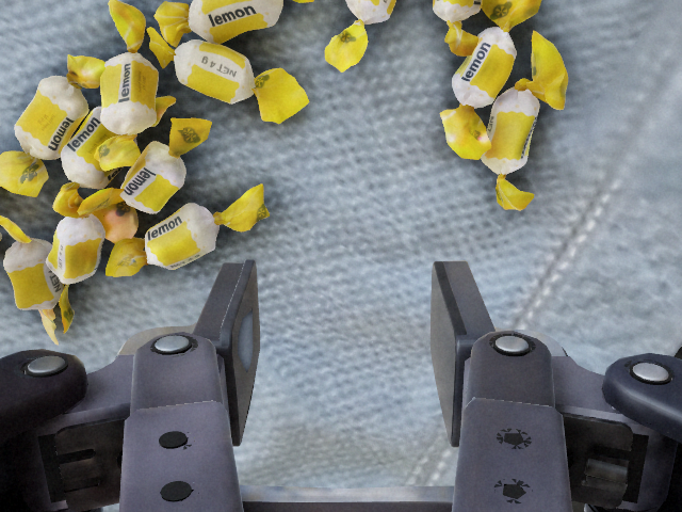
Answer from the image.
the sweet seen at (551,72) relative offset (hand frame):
right 6.4cm / up 3.7cm / forward 8.8cm
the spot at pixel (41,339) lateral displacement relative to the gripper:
left 11.0cm
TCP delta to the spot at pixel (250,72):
left 2.9cm / up 3.7cm / forward 9.0cm
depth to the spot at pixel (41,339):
27.0cm
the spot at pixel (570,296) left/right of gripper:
right
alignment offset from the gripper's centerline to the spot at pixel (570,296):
right 8.3cm / down 4.5cm
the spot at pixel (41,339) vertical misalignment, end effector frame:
down 5.9cm
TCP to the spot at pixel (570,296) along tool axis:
10.4cm
